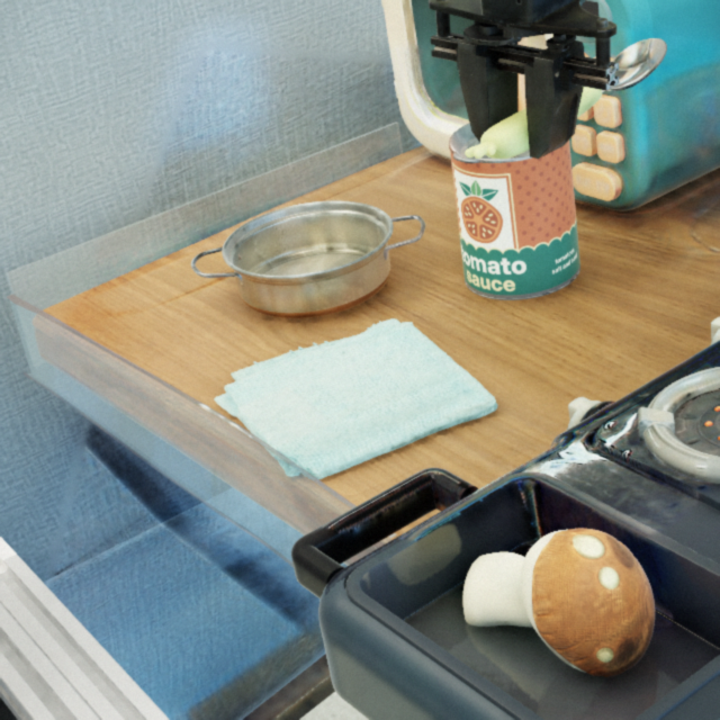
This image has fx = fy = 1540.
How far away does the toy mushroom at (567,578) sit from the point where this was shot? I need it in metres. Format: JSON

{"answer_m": 0.528}

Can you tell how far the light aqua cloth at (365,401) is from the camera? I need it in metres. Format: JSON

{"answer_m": 0.755}

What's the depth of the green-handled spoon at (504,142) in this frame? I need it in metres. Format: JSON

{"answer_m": 0.718}

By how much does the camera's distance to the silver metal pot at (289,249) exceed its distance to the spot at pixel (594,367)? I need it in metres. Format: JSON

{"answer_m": 0.160}

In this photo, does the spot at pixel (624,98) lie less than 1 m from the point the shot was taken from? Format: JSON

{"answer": true}

